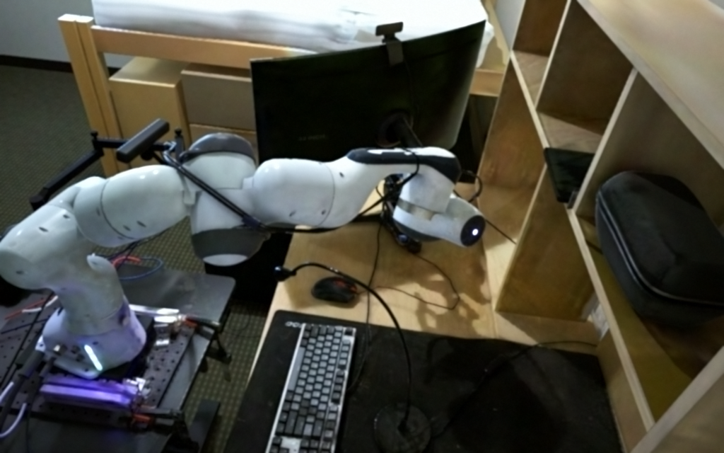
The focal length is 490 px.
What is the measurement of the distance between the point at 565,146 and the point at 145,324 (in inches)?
40.03

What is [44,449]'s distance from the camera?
3.235ft

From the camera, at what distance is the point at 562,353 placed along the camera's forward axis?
119.4cm

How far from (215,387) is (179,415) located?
95.6cm

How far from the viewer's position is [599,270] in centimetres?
72.9

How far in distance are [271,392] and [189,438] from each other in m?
0.207

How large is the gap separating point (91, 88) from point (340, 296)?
1.865 metres

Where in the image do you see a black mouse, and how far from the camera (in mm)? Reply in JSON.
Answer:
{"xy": [323, 289], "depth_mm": 1285}

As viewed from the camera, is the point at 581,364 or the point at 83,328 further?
the point at 581,364

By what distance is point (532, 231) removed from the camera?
1.112m

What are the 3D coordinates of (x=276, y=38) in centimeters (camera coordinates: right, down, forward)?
(-37.3, -82.3, 216.0)

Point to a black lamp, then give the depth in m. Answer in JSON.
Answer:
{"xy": [401, 432], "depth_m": 1.004}

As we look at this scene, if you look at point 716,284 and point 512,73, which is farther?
point 512,73

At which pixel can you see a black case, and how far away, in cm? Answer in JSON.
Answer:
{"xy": [647, 257], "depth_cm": 61.4}

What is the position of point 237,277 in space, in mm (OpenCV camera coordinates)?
(-545, 224, 2153)

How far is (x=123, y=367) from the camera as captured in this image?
106.3cm

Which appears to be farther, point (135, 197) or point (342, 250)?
point (342, 250)

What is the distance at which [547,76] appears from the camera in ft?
3.567

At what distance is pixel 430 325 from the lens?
1257mm

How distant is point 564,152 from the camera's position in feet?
3.191
